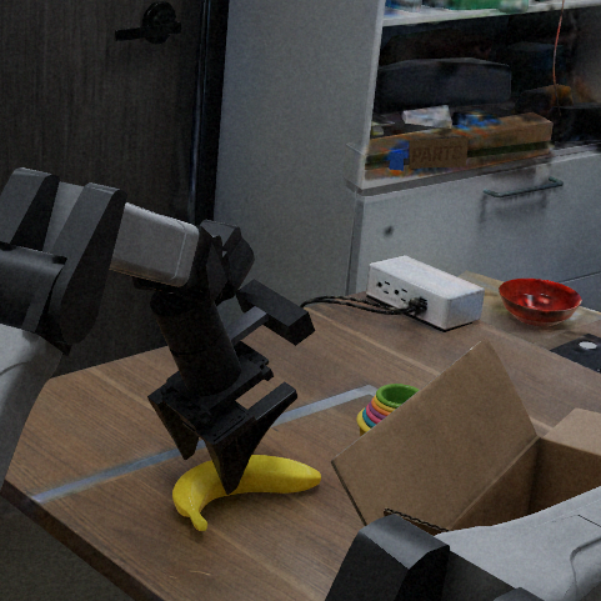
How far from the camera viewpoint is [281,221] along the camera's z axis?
323.0 centimetres

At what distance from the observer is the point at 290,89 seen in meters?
3.13

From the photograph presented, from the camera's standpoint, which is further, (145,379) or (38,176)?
(145,379)

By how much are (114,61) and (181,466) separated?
1.64m

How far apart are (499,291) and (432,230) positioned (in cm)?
56.0

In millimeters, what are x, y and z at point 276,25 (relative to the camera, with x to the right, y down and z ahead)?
(-49, -565, 3113)

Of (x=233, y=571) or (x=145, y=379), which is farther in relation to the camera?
(x=145, y=379)

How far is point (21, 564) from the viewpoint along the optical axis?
2.95 metres

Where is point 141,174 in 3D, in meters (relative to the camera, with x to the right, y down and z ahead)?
(-0.336, -0.268, 3.182)

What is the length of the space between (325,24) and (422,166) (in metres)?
0.35

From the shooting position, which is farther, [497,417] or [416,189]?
[416,189]

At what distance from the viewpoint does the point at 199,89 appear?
320.0 centimetres

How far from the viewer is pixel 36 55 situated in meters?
2.89

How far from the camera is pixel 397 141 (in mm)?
3083

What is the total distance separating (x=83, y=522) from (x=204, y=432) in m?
0.15

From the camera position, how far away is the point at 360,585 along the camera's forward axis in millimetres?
586

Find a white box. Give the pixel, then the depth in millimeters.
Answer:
(406,274), 1975 millimeters

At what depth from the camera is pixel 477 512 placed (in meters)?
1.28

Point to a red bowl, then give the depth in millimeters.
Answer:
(556, 307), 2734 millimeters
